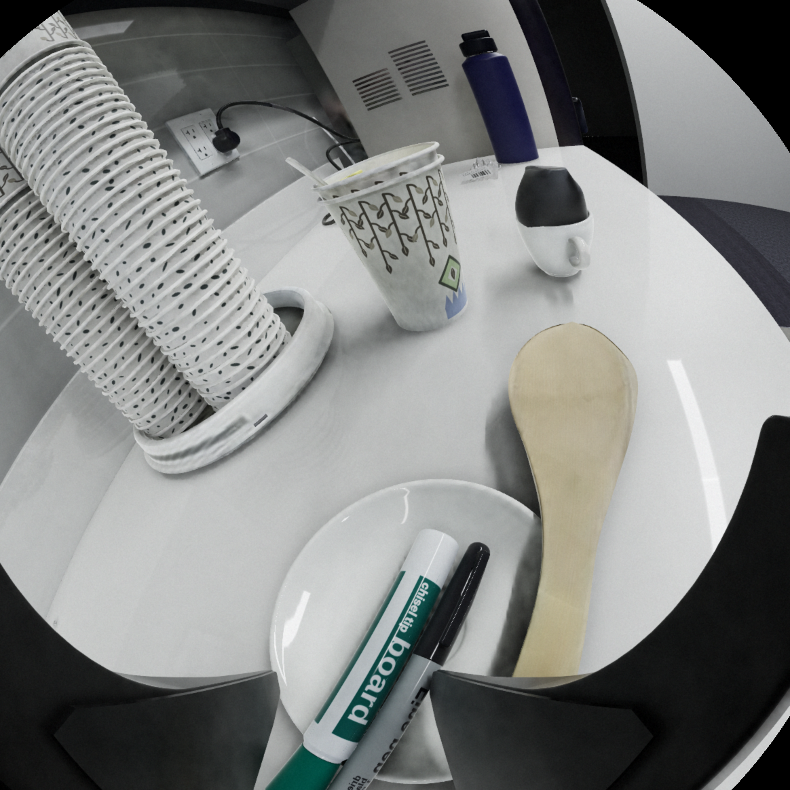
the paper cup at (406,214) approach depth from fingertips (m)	0.116
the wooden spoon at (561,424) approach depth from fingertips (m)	0.048
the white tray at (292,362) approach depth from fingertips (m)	0.178
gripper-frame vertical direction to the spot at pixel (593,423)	up
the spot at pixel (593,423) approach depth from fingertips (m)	0.042
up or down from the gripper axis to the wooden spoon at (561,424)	up
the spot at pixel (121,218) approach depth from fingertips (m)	0.089
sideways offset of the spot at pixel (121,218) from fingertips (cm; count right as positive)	-13.7
